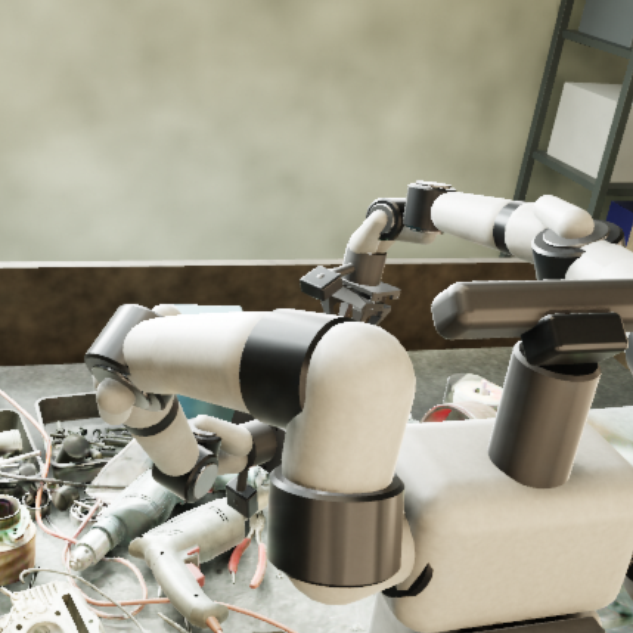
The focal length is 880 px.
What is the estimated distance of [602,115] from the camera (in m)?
2.86

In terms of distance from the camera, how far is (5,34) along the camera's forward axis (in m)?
2.43

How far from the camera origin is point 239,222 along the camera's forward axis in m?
2.96

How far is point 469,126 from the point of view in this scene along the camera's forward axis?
10.120ft

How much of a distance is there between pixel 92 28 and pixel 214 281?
1.20m

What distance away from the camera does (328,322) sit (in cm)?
61.8

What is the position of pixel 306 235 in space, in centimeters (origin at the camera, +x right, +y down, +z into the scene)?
(-3.8, -28.5, 307.4)

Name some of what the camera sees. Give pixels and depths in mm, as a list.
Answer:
- grey power drill [210,524]: 1252 mm

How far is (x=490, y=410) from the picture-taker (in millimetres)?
1132

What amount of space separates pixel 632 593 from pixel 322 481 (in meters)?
0.33

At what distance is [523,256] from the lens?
39.60 inches

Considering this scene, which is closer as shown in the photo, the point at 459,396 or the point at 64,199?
the point at 459,396

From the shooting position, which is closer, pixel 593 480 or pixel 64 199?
pixel 593 480

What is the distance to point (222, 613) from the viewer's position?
3.658 feet

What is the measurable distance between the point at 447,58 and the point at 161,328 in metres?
2.44

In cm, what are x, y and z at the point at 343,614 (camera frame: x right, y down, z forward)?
(3.3, 39.9, 122.4)

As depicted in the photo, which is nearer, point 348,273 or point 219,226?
point 348,273

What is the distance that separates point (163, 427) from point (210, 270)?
0.82 m
